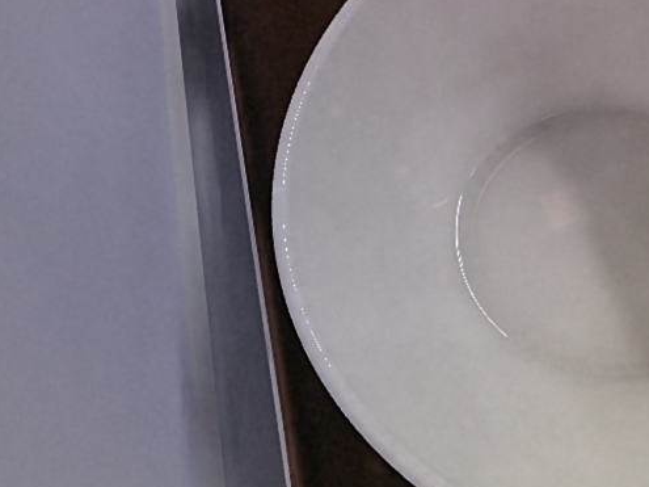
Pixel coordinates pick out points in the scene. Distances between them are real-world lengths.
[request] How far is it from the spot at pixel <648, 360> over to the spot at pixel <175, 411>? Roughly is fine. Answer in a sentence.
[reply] The vector from the spot at pixel <648, 360> to the spot at pixel <175, 411> has a length of 15 cm.
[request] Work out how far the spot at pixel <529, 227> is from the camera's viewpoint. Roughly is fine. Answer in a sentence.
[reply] The scene depth at the spot at pixel <529, 227> is 12 cm.
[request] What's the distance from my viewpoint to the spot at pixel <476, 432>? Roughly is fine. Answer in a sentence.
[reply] By my estimate, the spot at pixel <476, 432> is 9 cm from the camera.
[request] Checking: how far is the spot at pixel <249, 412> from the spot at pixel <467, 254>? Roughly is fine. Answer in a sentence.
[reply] The distance of the spot at pixel <249, 412> from the spot at pixel <467, 254> is about 11 cm.
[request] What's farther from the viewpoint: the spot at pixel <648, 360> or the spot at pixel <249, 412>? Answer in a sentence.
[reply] In terms of distance to the camera, between the spot at pixel <648, 360> and the spot at pixel <249, 412> the larger belongs to the spot at pixel <249, 412>.
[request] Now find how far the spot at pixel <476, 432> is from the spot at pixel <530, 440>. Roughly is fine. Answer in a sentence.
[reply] The distance separating the spot at pixel <530, 440> and the spot at pixel <476, 432> is roughly 1 cm.
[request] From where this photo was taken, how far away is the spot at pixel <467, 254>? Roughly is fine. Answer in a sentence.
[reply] From where the picture was taken, the spot at pixel <467, 254> is about 13 cm away.
